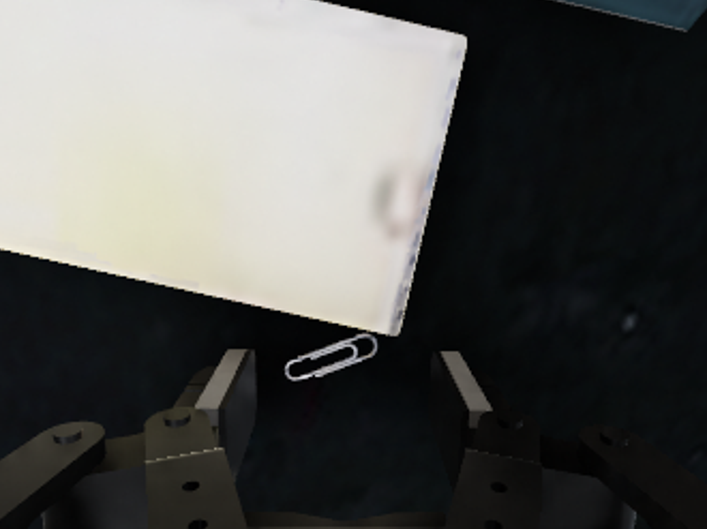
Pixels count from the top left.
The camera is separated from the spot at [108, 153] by 127 mm.
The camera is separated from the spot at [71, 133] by 126 mm.
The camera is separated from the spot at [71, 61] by 122 mm.
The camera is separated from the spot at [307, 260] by 133 mm.
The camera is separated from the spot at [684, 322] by 162 mm.
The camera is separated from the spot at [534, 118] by 150 mm.
